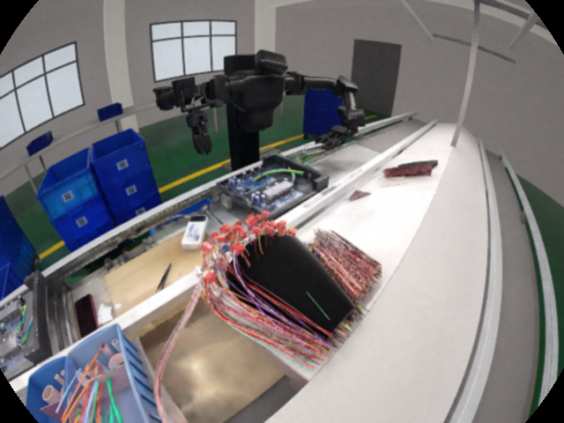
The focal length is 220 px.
Going straight from the blue circuit board located at <256, 183> to the dark grey tray located at <320, 182> covers 9.4 inches.
The dark grey tray located at <320, 182> is at a depth of 30.2 inches.
The distance from the camera to the white power bank located at <201, 222> is 29.9 inches.
In this image, the depth of pixel <286, 162> is roughly 35.5 inches.
As the crow flies, pixel <459, 382> to the white power bank located at <201, 222> is 35.9 inches.
